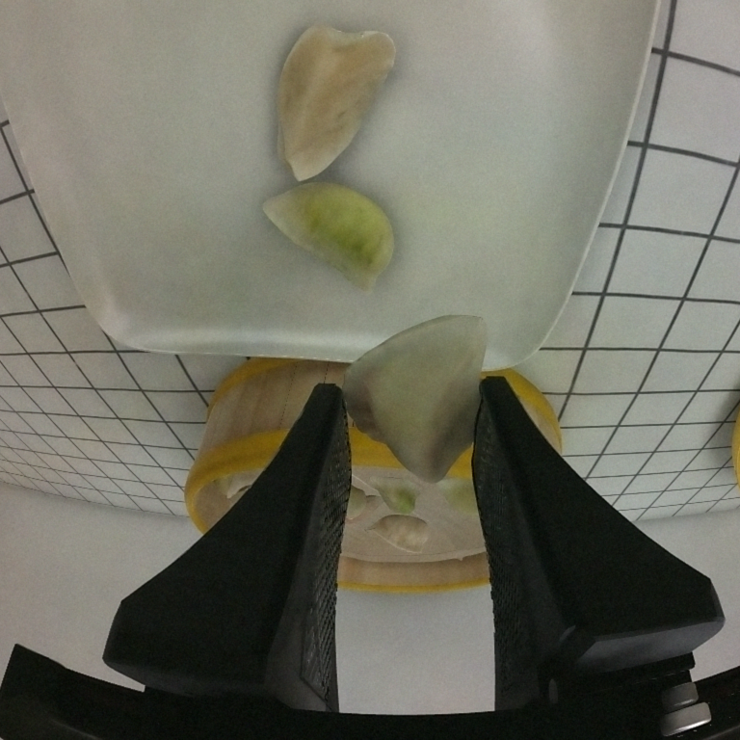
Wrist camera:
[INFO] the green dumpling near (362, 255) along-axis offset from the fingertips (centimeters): 7.5
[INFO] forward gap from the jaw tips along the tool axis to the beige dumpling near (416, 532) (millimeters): 106
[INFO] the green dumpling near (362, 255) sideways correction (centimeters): 1.8 left
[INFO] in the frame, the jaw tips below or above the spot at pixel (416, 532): above
